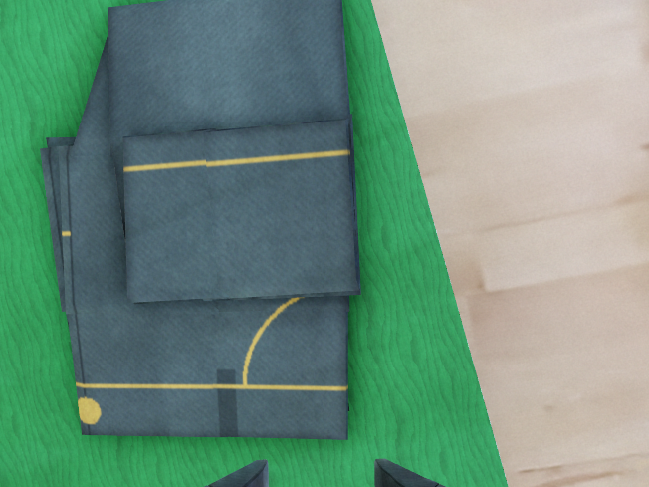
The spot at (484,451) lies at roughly 0.233 meters from the camera.
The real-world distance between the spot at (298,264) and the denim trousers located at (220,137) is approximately 0.072 meters.
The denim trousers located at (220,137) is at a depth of 0.200 meters.
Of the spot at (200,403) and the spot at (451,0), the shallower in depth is the spot at (200,403).
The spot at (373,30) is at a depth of 0.225 meters.
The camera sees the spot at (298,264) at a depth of 0.203 meters.
